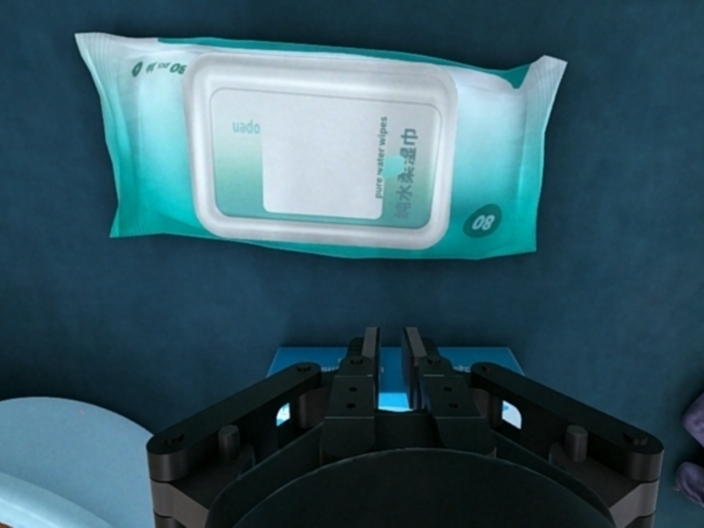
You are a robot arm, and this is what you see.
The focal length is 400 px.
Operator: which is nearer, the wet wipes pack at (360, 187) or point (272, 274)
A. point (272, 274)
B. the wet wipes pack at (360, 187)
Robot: B
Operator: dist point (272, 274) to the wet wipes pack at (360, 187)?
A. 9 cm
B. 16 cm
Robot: A
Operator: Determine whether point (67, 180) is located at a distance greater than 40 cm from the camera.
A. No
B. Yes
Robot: A
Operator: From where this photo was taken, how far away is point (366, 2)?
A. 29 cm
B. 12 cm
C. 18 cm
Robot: C
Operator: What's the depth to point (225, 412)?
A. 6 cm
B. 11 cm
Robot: B
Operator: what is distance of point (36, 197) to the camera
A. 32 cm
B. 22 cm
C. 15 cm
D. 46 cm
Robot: B
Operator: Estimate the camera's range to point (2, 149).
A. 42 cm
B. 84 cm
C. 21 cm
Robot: C
